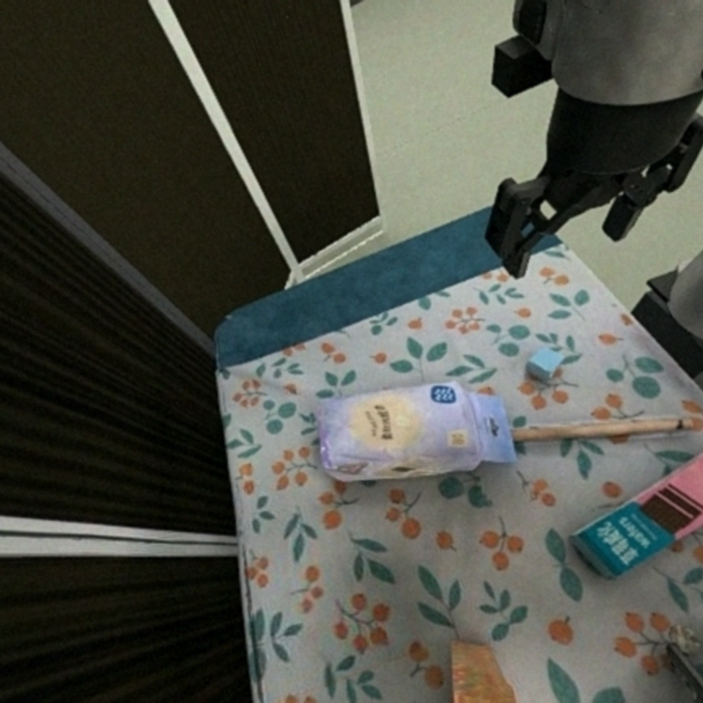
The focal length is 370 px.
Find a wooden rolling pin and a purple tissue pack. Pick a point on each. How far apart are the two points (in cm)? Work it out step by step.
Wooden rolling pin: at (650, 423), depth: about 49.5 cm
Purple tissue pack: at (397, 440), depth: about 50.5 cm
Gap across the image: about 34.0 cm
Depth gap = 50.5 - 49.5 = 1.0 cm
Distance = sqrt(gap across the image^2 + depth gap^2) = sqrt(34.0^2 + 1.0^2) = 34.0 cm
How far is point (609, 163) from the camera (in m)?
0.23
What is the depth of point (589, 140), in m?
0.22
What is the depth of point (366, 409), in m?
0.54
